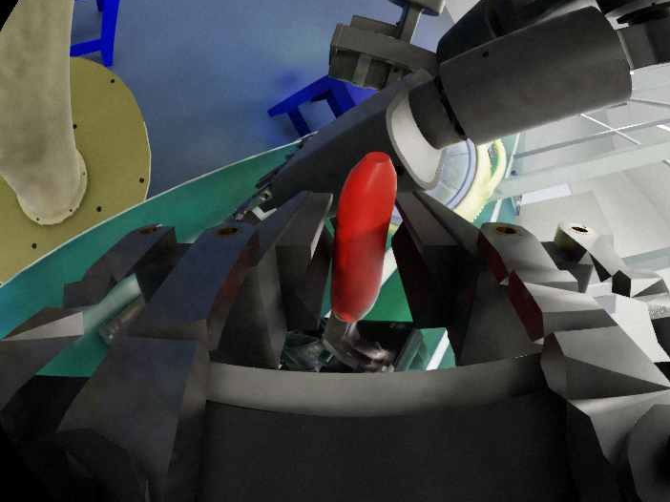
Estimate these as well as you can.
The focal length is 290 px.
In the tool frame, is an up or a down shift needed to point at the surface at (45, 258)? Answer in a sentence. In the gripper's frame, the vertical direction toward the surface at (45, 258) is down.
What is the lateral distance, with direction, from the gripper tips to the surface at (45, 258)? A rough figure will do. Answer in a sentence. To be in line with the surface at (45, 258), the fingertips should slide 31 centimetres to the left.
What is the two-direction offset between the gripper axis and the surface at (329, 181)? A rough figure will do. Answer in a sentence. In the end effector's frame, pointing the fingers straight at the surface at (329, 181) calls for a shift of 2 centimetres to the left and 1 centimetre up.
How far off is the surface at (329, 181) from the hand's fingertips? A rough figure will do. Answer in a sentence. The Euclidean distance from the gripper fingertips to the surface at (329, 181) is 4 centimetres.
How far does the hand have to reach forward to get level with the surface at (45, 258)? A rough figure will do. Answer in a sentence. Measured along the approach axis, the fingertips are short of the surface at (45, 258) by 3 centimetres.
